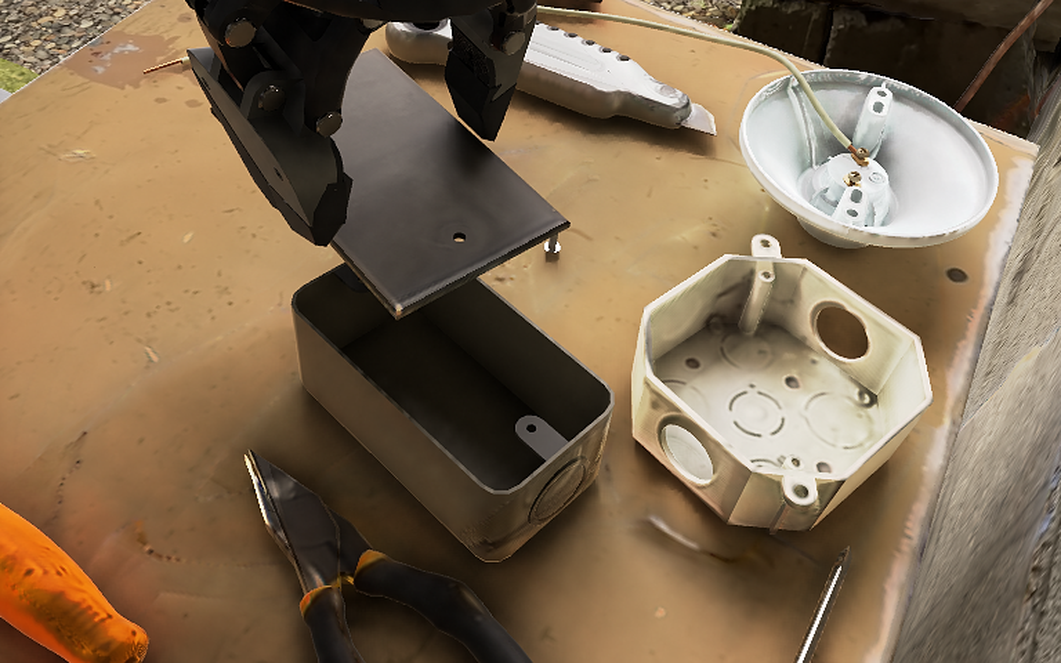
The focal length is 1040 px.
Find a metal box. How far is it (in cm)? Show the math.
Location: (485, 416)
Edges: (335, 267), (571, 500)
Span in the image = √((571 - 335)² + (500 - 267)²) = 332 px
Physical span ≈ 11.1 cm
Distance = focal length · physical span / span in the image = 1040 · 11.1 / 332 = 34.8 cm
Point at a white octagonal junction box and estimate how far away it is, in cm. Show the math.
Location: (772, 456)
Edges: (671, 289), (870, 475)
Span in the image = √((870 - 671)² + (475 - 289)²) = 272 px
Physical span ≈ 9.2 cm
Distance = focal length · physical span / span in the image = 1040 · 9.2 / 272 = 35.2 cm
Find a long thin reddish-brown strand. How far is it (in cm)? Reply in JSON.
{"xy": [982, 72], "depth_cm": 114.9}
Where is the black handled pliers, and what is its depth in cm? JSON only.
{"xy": [343, 547], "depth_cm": 32.7}
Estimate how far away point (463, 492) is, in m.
0.31
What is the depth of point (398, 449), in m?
0.33
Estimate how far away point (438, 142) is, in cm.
34.6
